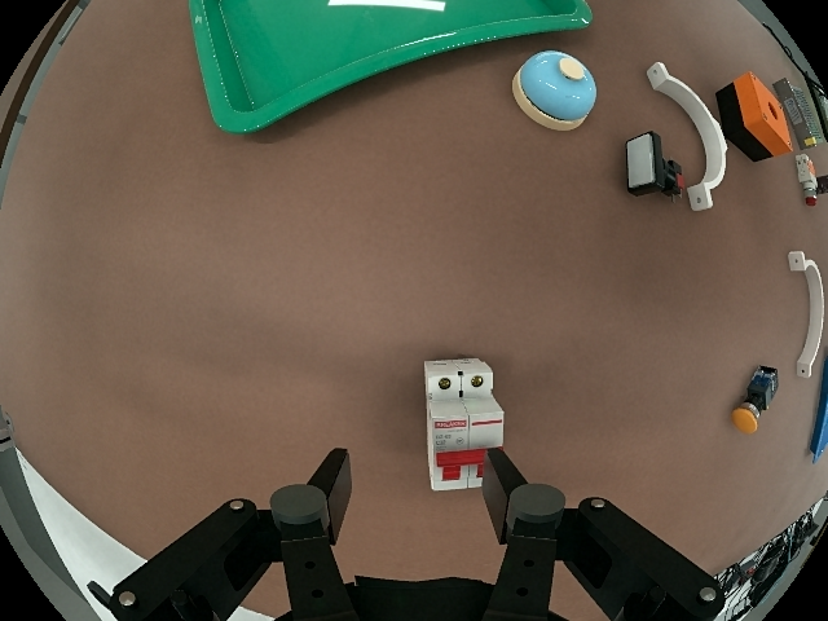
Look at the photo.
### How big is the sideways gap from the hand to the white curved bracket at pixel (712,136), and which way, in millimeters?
right 298 millimeters

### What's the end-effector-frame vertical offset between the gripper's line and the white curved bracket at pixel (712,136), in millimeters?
up 240 millimeters

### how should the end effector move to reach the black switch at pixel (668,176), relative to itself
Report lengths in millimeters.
right 202 millimeters, up 173 millimeters, forward 64 millimeters

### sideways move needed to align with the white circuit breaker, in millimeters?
right 30 millimeters

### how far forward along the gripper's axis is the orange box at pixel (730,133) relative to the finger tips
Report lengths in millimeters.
about 77 millimeters

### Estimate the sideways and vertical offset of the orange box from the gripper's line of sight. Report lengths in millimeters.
right 353 millimeters, up 263 millimeters

